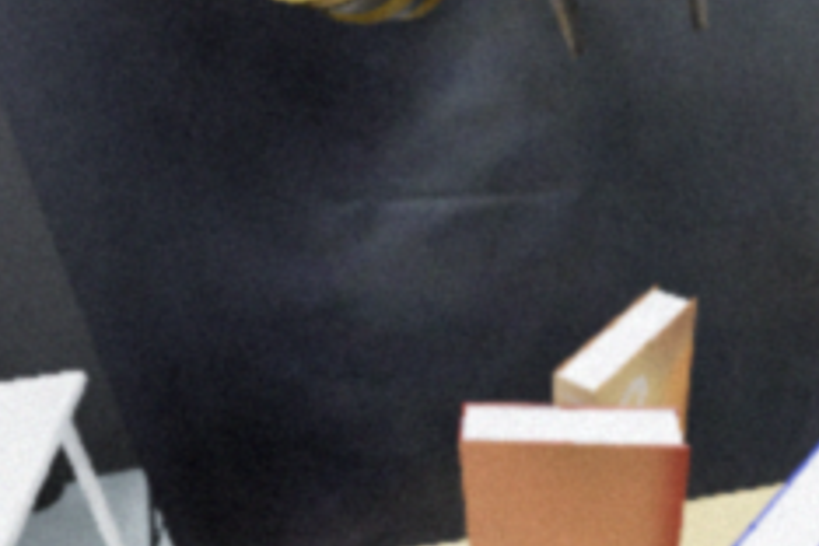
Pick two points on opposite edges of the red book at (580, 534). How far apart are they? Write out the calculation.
True size ≈ 15.8 cm
Endpoints: (469, 532), (681, 537)
Size in pixels = sqrt((681 - 469)^2 + (537 - 532)^2) = 212 px
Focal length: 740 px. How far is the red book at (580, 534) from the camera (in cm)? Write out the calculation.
Distance from the camera = focal length * true size / size in pixels = 740 * 15.8 / 212 = 55.2 cm
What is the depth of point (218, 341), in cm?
104.0
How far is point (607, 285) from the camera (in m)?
1.027
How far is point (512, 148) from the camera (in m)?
0.938
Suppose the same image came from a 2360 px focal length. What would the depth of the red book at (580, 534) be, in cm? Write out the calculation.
Distance from the camera = focal length * true size / size in pixels = 2360 * 15.8 / 212 = 175.9 cm
